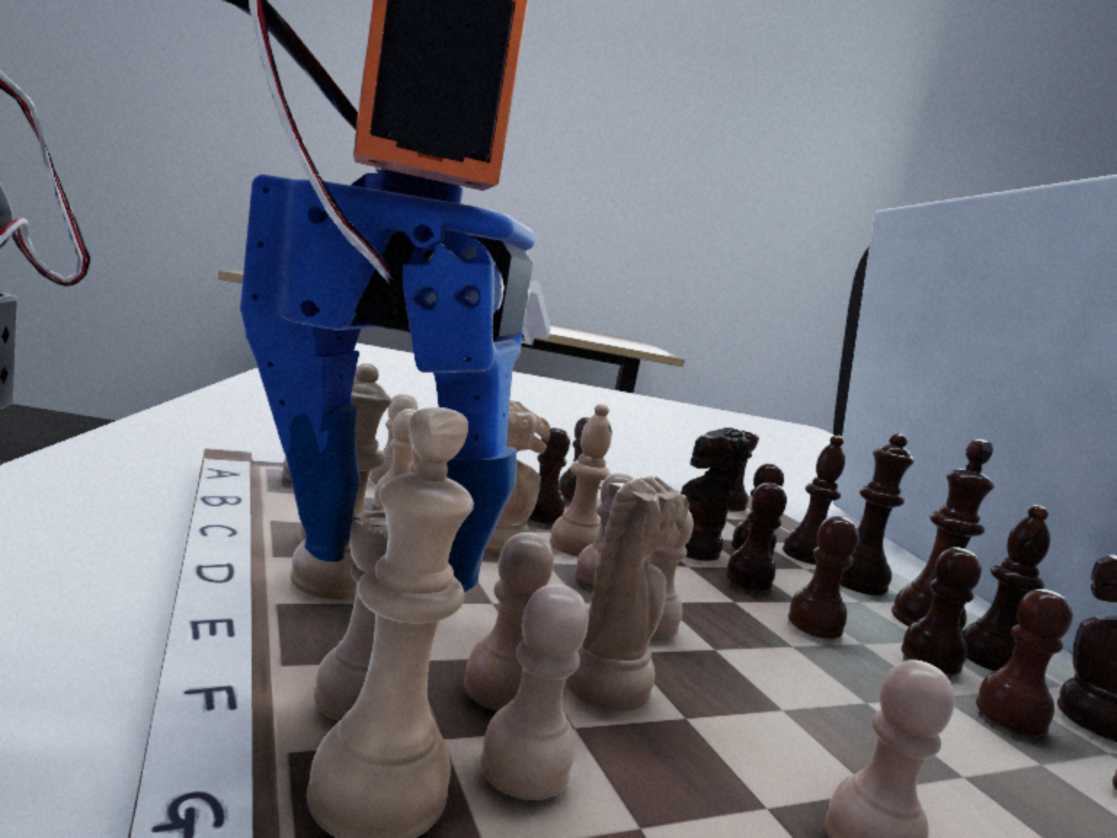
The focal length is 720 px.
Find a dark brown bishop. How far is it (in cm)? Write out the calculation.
Position in the image: (832, 454)
Opposite edges: (796, 559), (842, 438)
Size in the image = √((842 - 796)² + (559 - 438)²) = 129 px
True size ≈ 7.5 cm
Depth = focal length · true size / size in the image = 720 · 7.5 / 129 = 41.9 cm
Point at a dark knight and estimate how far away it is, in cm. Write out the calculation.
Position in the image: (711, 492)
Opposite edges: (691, 558), (726, 427)
Size in the image = √((726 - 691)² + (558 - 427)²) = 136 px
True size ≈ 7.2 cm
Depth = focal length · true size / size in the image = 720 · 7.2 / 136 = 38.1 cm
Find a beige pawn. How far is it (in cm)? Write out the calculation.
Position in the image: (551, 645)
Opposite edges: (519, 798), (561, 585)
Size in the image = √((561 - 519)² + (798 - 585)²) = 217 px
True size ≈ 5.3 cm
Depth = focal length · true size / size in the image = 720 · 5.3 / 217 = 17.6 cm
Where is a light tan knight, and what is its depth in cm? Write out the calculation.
Position in the image: (617, 592)
Opposite edges: (604, 709), (652, 475)
Size in the image = √((652 - 604)² + (709 - 475)²) = 239 px
True size ≈ 7.4 cm
Depth = focal length · true size / size in the image = 720 · 7.4 / 239 = 22.3 cm
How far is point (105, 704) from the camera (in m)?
0.200
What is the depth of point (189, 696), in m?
0.188
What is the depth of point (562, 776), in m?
0.178
